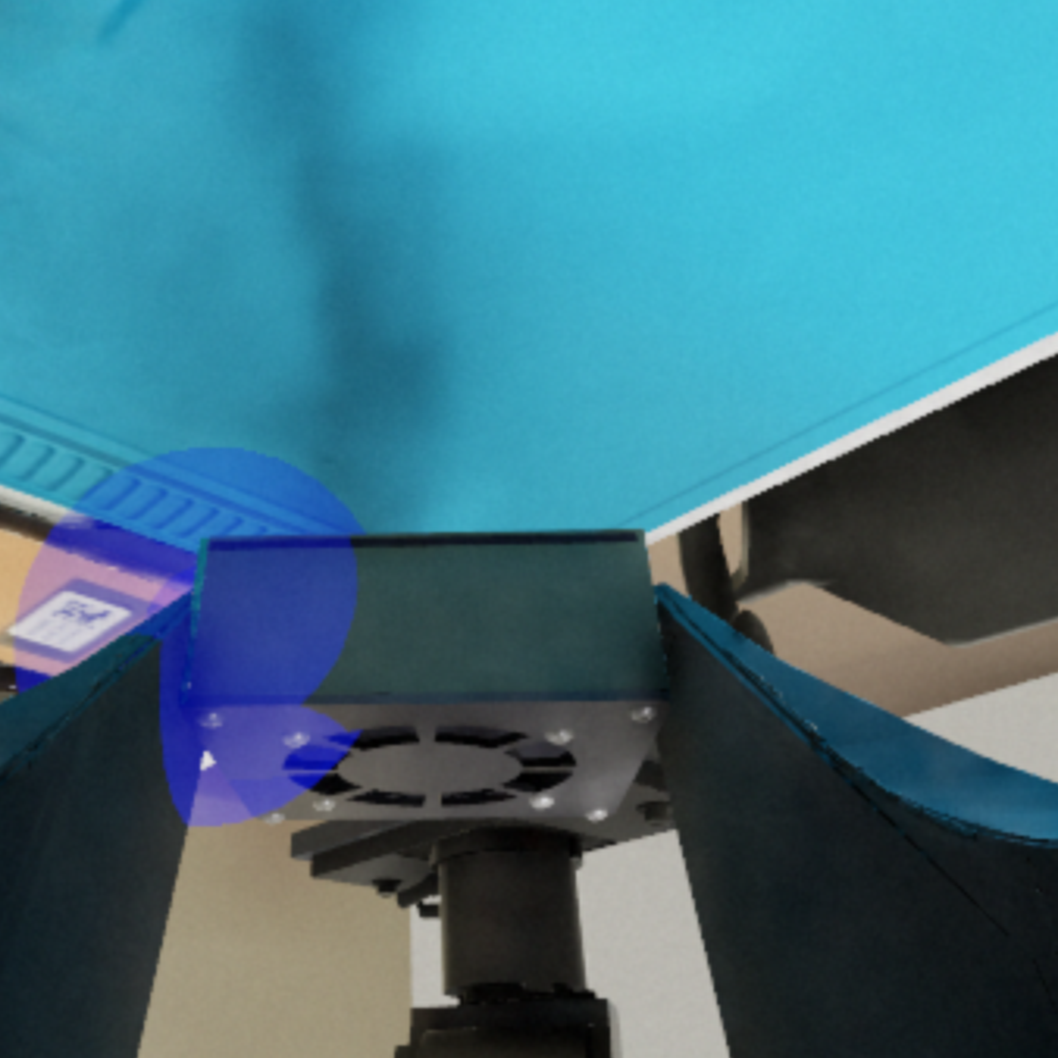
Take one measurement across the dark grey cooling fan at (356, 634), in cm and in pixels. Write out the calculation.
Physical size ~ 8.3 cm
Endpoints: (16, 640), (660, 629)
Size in pixels = sqrt((660 - 16)**2 + (640 - 629)**2) = 644 px
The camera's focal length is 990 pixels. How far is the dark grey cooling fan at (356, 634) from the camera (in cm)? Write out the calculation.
Distance from the camera = focal length * physical size / size in pixels = 990 * 8.3 / 644 = 12.8 cm
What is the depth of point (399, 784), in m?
0.156
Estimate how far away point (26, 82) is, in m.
0.145
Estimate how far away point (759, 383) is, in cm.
20.5
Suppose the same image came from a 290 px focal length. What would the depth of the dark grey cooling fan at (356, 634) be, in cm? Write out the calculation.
Distance from the camera = focal length * physical size / size in pixels = 290 * 8.3 / 644 = 3.7 cm
